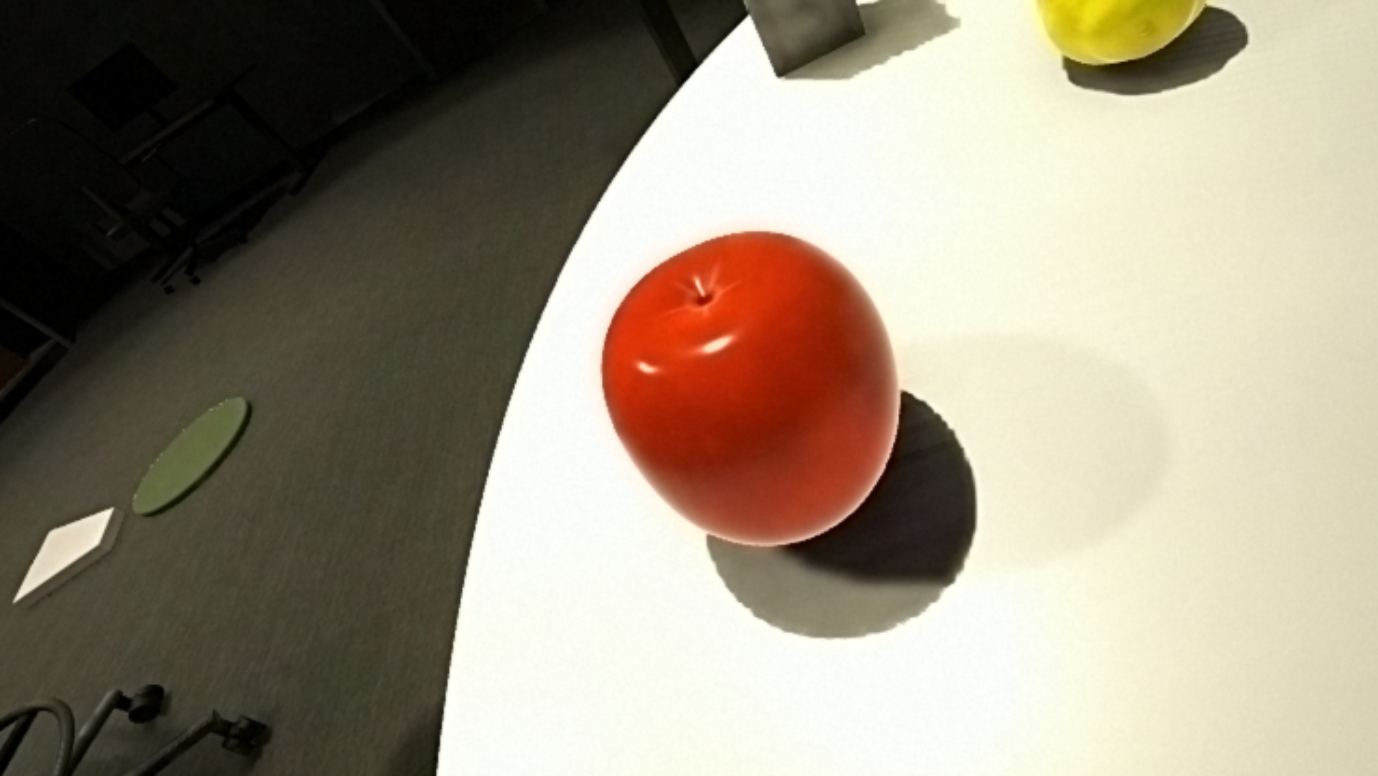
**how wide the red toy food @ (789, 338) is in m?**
The estimated width of the red toy food @ (789, 338) is 0.068 m.

